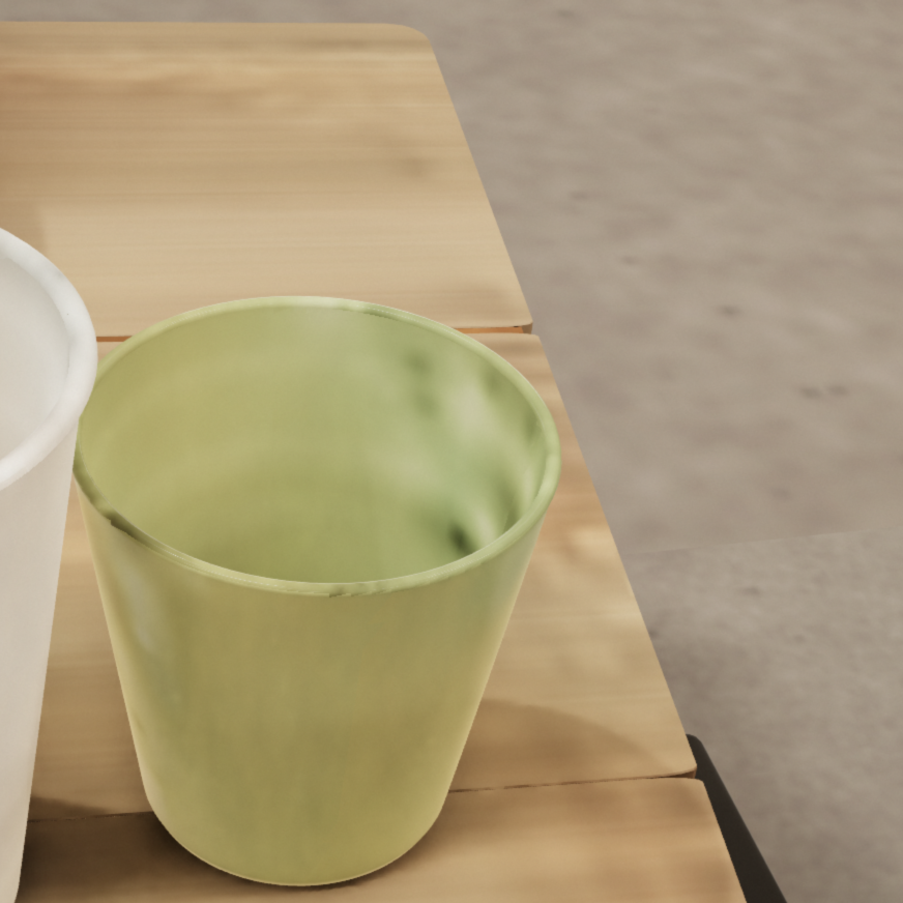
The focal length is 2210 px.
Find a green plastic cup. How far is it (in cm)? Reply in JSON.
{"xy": [264, 507], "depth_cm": 39.7}
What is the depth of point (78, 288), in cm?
51.5
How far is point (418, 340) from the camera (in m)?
0.378
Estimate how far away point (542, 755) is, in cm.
41.1
